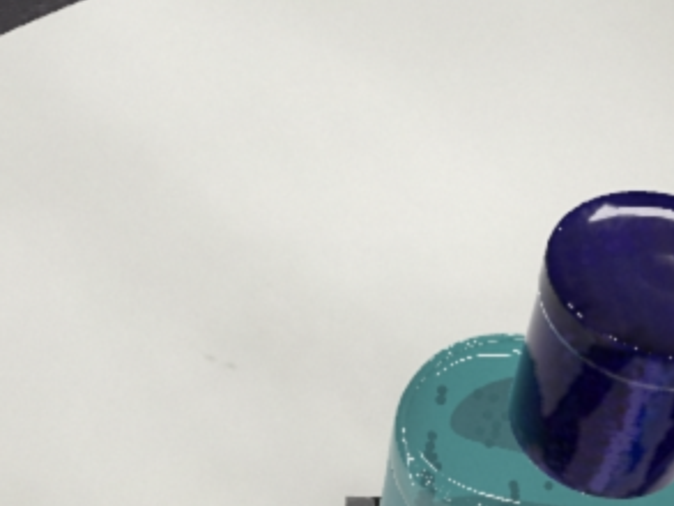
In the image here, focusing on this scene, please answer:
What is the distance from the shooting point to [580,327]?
3.98 inches

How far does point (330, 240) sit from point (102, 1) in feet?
0.582

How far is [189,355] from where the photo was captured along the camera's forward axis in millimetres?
330

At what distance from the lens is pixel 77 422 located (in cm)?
31.2

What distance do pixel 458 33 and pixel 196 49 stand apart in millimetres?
111

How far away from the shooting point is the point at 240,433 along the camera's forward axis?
1.016 feet

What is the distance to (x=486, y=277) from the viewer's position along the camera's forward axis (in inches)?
13.97

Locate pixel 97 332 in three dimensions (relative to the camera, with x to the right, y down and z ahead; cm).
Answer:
(-7.8, 2.6, 33.6)

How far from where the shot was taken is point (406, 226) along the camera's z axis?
0.371 m

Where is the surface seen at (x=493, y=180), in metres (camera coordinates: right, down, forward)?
(0.057, -0.026, 0.388)

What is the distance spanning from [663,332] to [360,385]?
0.227 metres

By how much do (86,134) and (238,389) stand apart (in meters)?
0.138

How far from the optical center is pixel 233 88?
1.390ft

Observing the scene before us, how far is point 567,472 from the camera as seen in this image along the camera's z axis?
0.116 m

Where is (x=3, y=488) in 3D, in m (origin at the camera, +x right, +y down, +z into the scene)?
(-0.097, 0.068, 0.295)

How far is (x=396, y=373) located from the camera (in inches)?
12.84
